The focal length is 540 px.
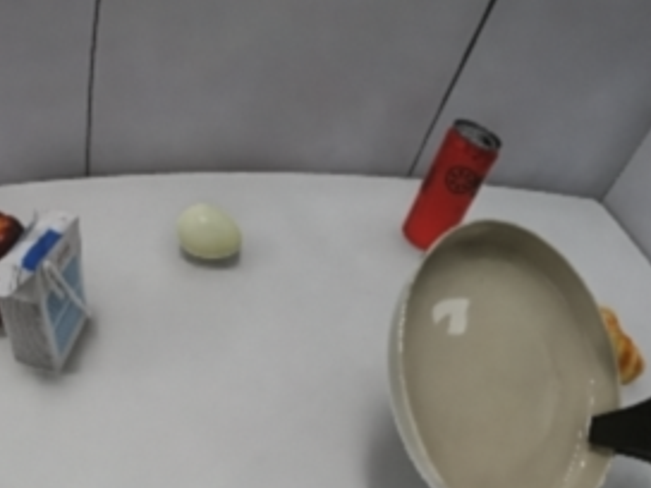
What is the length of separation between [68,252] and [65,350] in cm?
7.8

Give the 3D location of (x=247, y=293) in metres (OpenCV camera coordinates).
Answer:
(-0.070, 0.043, 0.478)

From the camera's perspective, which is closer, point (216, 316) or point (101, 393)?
point (101, 393)

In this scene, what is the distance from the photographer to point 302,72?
1.820ft

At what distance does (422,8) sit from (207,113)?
0.823ft

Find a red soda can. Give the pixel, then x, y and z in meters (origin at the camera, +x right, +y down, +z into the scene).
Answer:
[467, 137], at (0.138, -0.109, 0.516)

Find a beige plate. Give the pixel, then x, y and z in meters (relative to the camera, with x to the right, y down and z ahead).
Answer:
(482, 295), at (0.108, 0.033, 0.358)

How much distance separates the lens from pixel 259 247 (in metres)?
0.528

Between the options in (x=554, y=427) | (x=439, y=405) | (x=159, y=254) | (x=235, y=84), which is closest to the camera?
(x=439, y=405)

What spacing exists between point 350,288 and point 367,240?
3.24 inches

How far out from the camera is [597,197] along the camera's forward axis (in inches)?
34.13

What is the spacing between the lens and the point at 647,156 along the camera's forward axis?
0.774 m

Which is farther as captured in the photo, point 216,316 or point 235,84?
point 235,84

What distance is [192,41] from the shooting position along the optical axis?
1.610 ft

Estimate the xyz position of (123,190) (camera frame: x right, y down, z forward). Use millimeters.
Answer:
(-212, -63, 545)

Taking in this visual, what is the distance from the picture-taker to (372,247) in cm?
57.6

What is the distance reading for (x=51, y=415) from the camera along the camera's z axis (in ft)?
1.114

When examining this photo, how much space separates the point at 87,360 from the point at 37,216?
0.119 meters

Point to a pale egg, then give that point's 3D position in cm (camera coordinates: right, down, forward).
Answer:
[204, 226], at (-10.6, -1.8, 46.7)

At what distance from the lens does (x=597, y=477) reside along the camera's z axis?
0.318 metres
